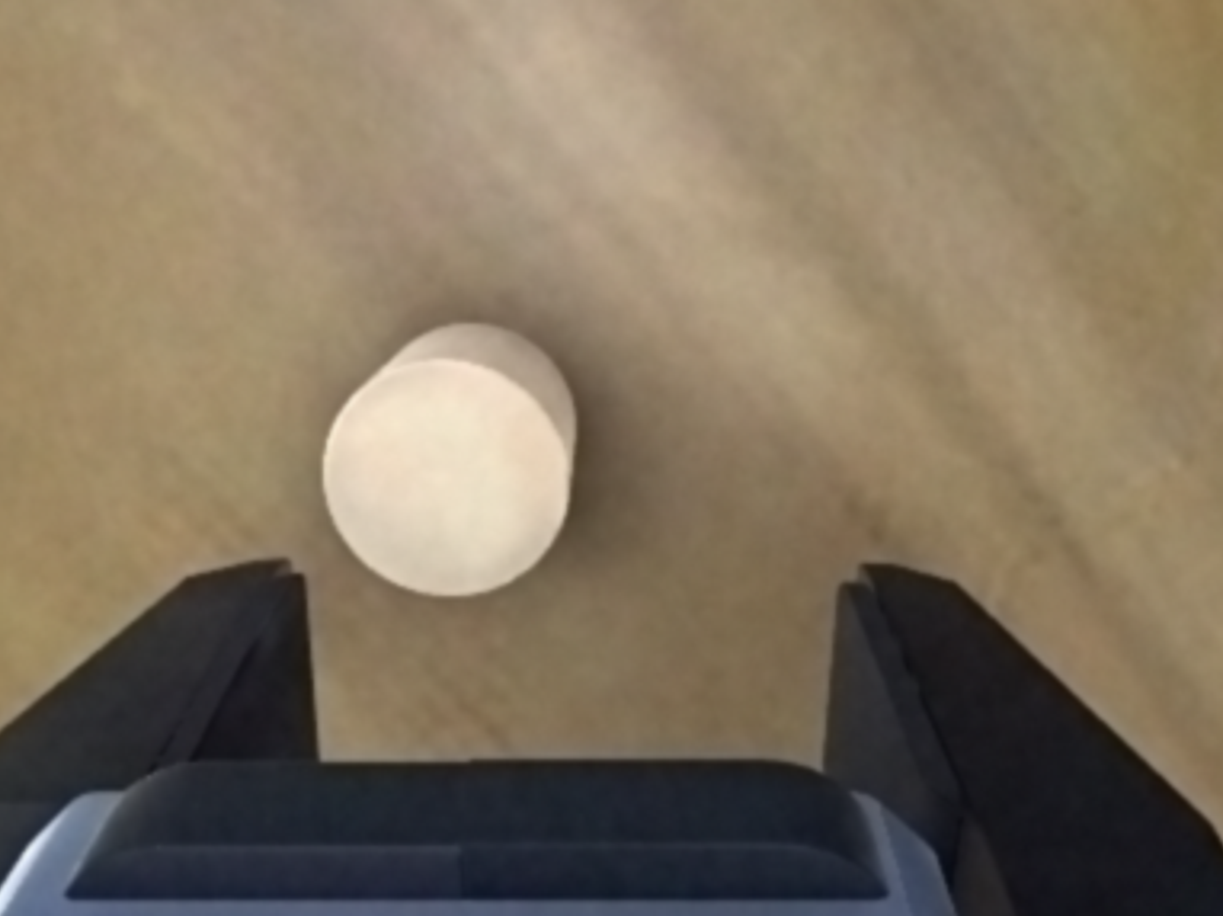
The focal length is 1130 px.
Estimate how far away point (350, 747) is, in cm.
17.8
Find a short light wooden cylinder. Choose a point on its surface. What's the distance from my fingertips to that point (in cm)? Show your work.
Where the fingertips would meet: at (576, 656), depth ≈ 10.5 cm
Short light wooden cylinder: at (446, 491), depth ≈ 13.4 cm
Forward = object depth - fingertip depth = 13.4 - 10.5 = 2.9 cm
Right of the fingertips ≈ -1.7 cm
Down from the fingertips ≈ -1.5 cm
Total distance = sqrt(forward^2 + right^2 + down^2) = sqrt(2.9^2 + (-1.7)^2 + (-1.5)^2) = 3.7 cm
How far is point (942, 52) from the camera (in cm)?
15.0
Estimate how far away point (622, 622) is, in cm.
17.3
